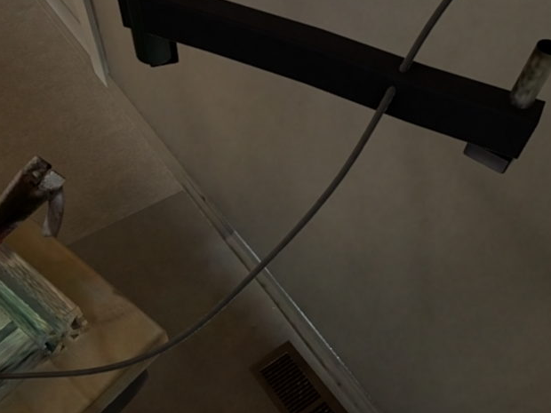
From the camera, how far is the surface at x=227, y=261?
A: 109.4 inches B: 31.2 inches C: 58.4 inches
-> C
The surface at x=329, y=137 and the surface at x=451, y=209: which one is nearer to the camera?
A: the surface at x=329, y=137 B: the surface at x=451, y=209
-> B
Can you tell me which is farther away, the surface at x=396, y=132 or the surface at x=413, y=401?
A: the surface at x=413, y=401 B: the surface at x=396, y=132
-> A
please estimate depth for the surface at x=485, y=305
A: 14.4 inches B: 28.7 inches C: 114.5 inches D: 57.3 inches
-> B
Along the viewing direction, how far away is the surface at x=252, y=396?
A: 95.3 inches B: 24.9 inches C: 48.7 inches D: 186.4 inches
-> C
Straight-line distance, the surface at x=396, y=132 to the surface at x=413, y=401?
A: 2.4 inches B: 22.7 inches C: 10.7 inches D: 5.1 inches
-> B
